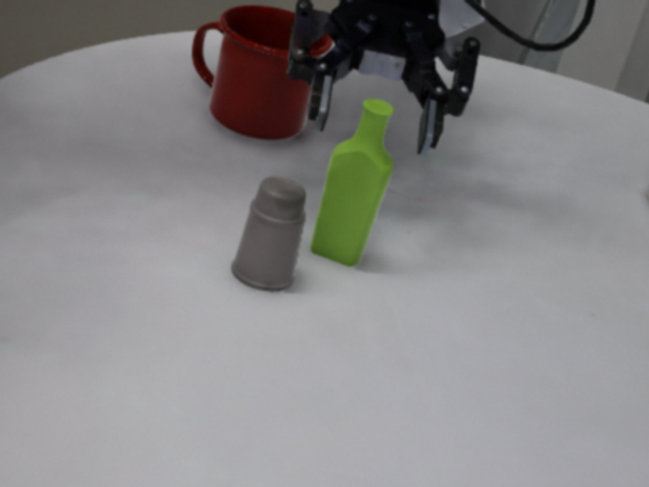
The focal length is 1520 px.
distant one of the red cup at (241,84), the toy pepper shaker at (260,237): the red cup
the surface at (421,62) observed depth: 42.2 inches
the surface at (175,62) vs the surface at (448,61) closest: the surface at (448,61)
the surface at (260,290) depth estimate: 40.0 inches
closer to camera (the surface at (598,257) vs the surface at (38,298)): the surface at (38,298)
the toy pepper shaker at (260,237) ↔ the red cup at (241,84) distance: 8.8 inches
